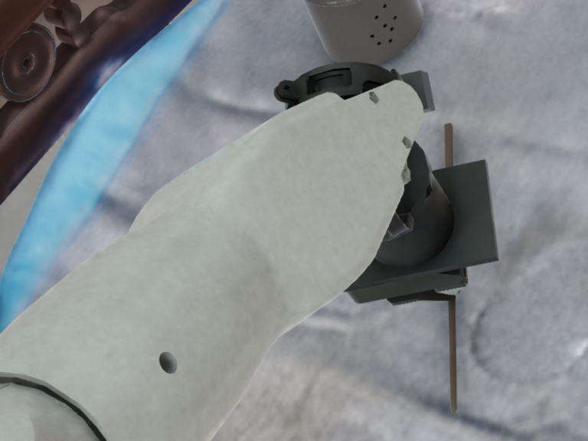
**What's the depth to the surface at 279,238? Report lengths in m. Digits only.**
1.07

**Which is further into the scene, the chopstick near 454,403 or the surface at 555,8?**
surface at 555,8

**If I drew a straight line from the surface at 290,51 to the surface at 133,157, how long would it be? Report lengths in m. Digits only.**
0.14

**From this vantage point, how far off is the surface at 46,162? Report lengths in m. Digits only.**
2.57

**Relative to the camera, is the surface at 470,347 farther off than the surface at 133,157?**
No.

